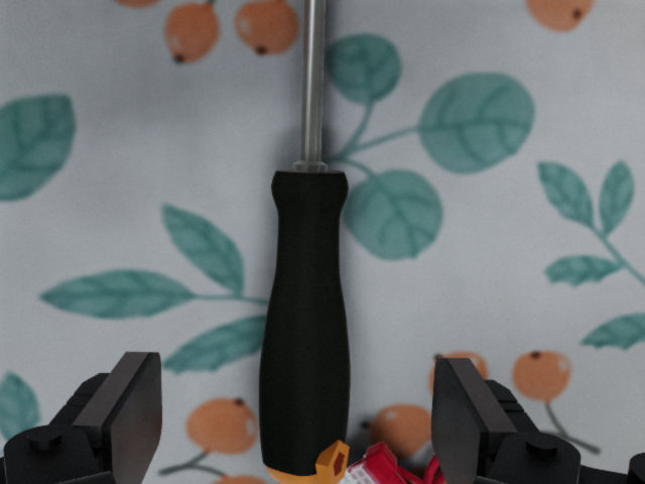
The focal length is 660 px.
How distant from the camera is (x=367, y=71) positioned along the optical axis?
20.2 cm

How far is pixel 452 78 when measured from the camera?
8.01 inches

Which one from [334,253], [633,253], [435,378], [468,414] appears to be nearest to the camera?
[468,414]

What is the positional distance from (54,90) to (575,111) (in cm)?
16.0

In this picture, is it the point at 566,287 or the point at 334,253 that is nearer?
the point at 334,253

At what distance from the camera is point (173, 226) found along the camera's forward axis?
210 mm

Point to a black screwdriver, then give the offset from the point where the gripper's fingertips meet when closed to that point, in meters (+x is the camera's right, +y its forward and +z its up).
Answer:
(311, 214), offset (0.003, 0.038, 0.043)

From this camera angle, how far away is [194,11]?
19.7 centimetres

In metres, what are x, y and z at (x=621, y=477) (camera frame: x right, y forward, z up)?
(0.049, 0.108, -0.038)

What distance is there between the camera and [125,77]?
20.0 centimetres

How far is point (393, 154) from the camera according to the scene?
8.19 inches

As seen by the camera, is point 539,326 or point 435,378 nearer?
point 435,378

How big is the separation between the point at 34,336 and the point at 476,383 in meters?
0.150

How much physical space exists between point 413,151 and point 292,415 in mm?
89

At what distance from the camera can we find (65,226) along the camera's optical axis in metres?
0.209

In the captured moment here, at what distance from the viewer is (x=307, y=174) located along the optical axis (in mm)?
185

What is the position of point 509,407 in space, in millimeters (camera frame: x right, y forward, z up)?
(37, 131, -33)
